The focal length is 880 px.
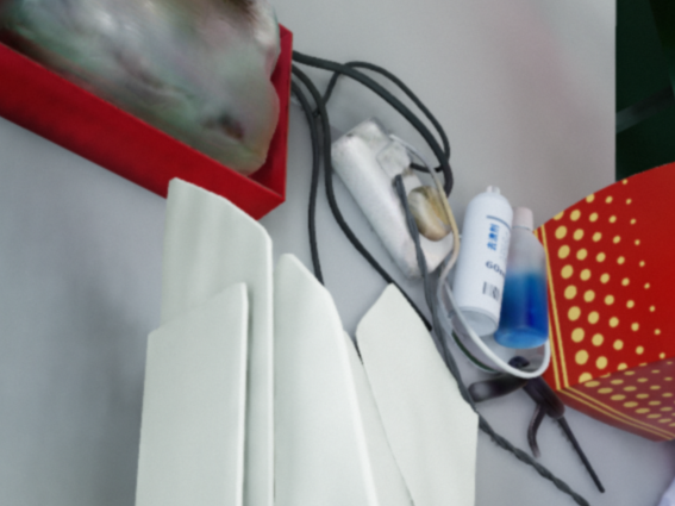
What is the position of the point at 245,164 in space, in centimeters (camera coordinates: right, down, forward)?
(-5.4, -5.2, 52.2)

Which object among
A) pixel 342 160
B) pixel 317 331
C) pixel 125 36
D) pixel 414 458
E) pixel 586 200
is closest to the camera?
pixel 317 331

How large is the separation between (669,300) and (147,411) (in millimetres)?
488

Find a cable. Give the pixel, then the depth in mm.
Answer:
[444,319], 672 mm

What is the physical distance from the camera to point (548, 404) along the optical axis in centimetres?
72.2

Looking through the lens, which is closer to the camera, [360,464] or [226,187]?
[360,464]

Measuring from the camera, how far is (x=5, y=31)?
0.43 meters

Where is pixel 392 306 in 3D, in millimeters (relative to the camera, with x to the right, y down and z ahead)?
(39, 38, 633)

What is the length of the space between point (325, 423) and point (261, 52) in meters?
0.35

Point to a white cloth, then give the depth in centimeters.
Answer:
(354,449), 21.8 centimeters

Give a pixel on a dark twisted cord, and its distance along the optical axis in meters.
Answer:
(420,261), 0.635 meters

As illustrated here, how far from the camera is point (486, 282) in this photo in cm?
66.9

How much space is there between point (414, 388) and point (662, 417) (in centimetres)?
29.9

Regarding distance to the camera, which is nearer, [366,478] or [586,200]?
[366,478]

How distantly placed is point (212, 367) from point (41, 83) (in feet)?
0.75

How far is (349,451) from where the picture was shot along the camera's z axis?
22.0 centimetres

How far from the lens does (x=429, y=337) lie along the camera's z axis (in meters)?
0.65

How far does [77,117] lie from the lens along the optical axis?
465 millimetres

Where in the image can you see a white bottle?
[472, 279]

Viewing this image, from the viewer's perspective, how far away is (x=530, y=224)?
740 millimetres

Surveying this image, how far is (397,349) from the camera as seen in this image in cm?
61.8
